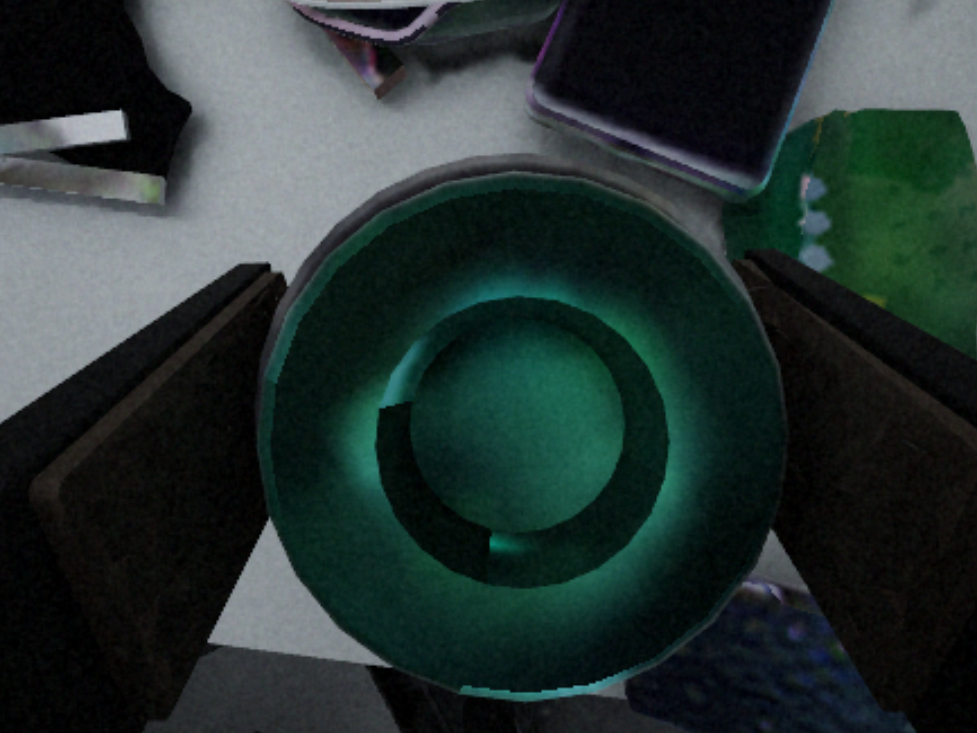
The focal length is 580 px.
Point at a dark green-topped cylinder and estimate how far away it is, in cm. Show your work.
Position in the image: (499, 499)
Edge pixels: (482, 155), (559, 696)
Size in pixels = √((559 − 482)² + (696 − 155)²) = 546 px
Real size ≈ 4.9 cm
Distance from the camera = focal length × real size ÷ size in pixels = 580 × 4.9 ÷ 546 = 5.2 cm
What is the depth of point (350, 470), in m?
0.05
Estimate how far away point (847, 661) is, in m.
0.17
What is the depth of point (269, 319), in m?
0.07
